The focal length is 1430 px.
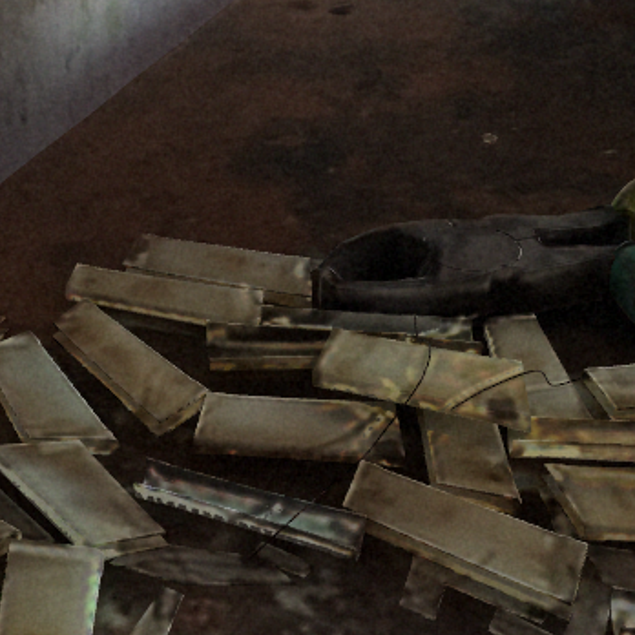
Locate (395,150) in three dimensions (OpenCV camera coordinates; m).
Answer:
(0.019, -0.042, 0.357)

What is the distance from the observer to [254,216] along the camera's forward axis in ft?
1.061

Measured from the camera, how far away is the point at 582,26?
442 millimetres

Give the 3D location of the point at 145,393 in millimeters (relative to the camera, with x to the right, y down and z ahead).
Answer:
(-31, 13, 253)

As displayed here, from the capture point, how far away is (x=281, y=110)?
14.87 inches

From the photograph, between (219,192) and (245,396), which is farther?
(219,192)

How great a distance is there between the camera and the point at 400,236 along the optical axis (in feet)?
0.966

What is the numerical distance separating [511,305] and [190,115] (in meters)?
0.123

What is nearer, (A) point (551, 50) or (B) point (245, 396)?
(B) point (245, 396)

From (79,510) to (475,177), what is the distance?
0.156m

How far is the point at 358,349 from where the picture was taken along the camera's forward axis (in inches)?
10.16

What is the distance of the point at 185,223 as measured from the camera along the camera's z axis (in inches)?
12.56

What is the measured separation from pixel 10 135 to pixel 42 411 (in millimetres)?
226

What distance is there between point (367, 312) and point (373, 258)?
1.9 cm

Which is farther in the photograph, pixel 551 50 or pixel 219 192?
pixel 551 50

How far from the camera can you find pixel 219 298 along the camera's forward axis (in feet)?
0.927

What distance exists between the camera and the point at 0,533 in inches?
8.56
